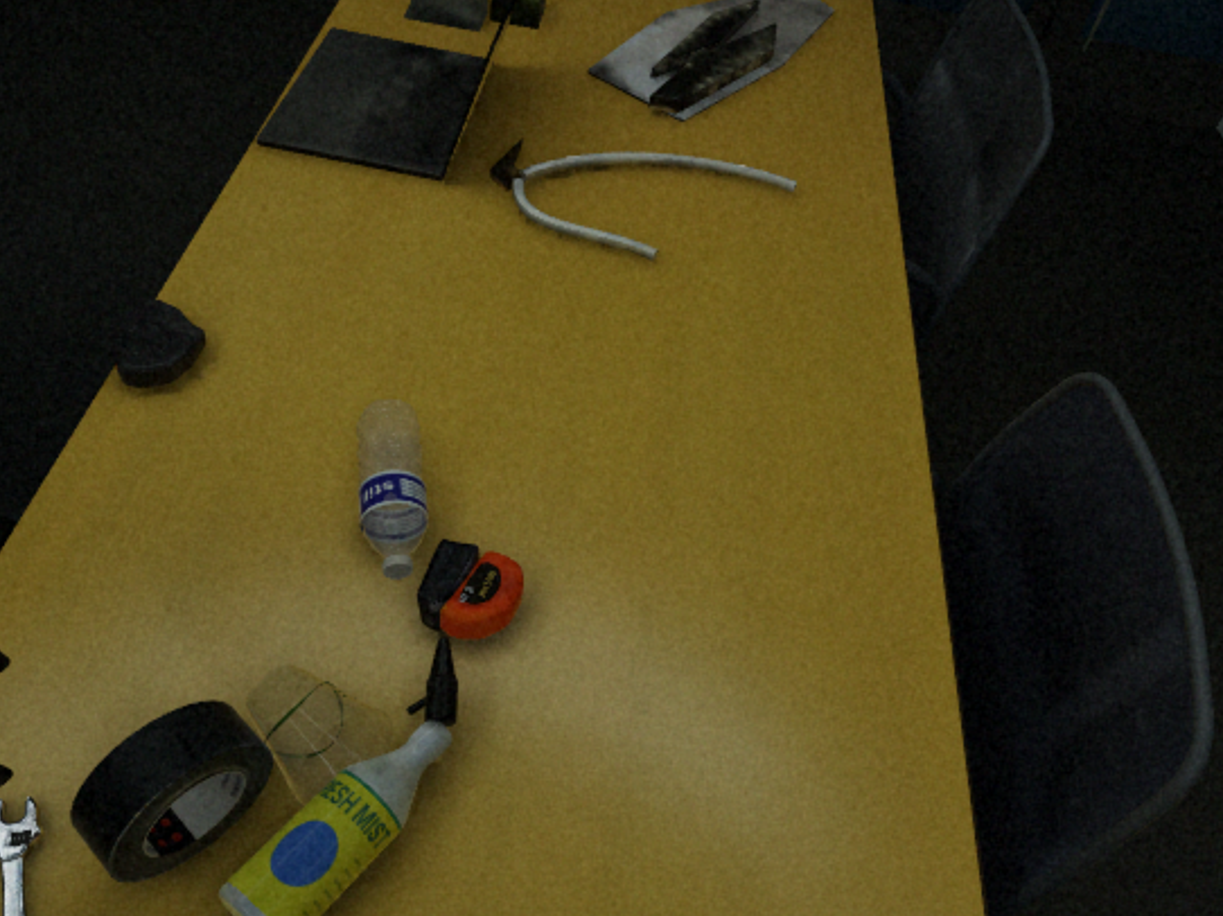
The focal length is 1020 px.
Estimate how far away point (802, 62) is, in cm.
169.6
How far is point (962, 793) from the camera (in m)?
0.901
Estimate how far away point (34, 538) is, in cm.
92.2
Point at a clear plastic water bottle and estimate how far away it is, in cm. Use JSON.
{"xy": [384, 479], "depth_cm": 94.5}
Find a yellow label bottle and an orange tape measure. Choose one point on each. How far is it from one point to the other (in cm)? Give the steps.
Yellow label bottle: at (326, 826), depth ≈ 73.8 cm
Orange tape measure: at (470, 603), depth ≈ 90.0 cm
Difference in the image plane ≈ 15.5 cm
Depth difference = 90.0 - 73.8 = 16.2 cm
Straight-line distance = sqrt(difference in the image plane^2 + depth difference^2) = sqrt(15.5^2 + 16.2^2) = 22.4 cm
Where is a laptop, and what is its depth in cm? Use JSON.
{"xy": [332, 98], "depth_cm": 140.5}
